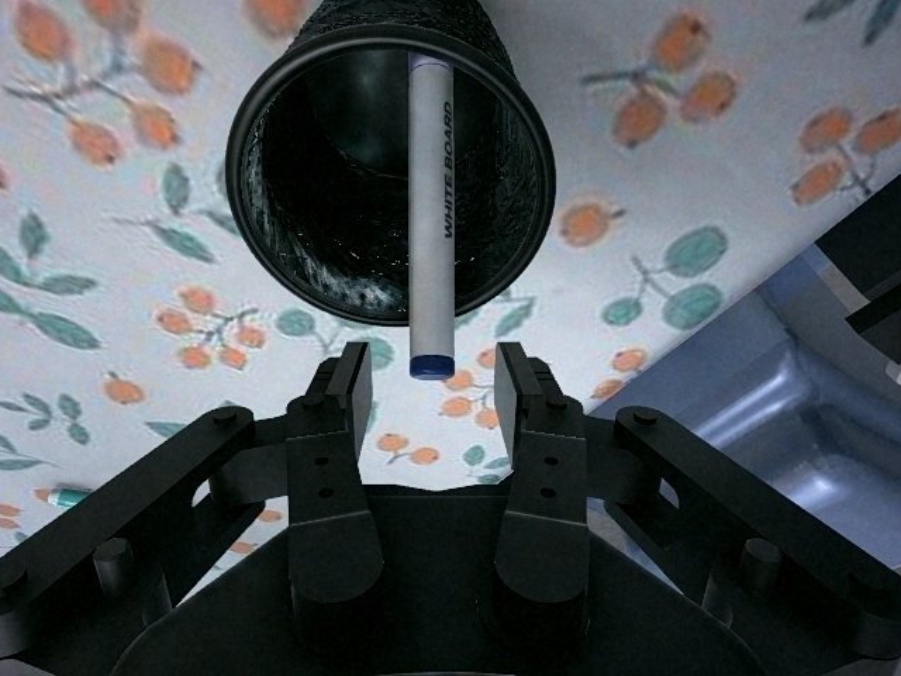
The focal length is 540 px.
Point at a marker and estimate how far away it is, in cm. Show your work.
Location: (439, 321)
Edge pixels: (408, 221), (454, 221)
Span in the image = 454 - 408 = 46 px
Physical span ~ 1.5 cm
Depth = focal length * physical span / span in the image = 540 * 1.5 / 46 = 17.6 cm
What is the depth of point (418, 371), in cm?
15.9
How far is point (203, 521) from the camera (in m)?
0.116
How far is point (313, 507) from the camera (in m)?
0.083
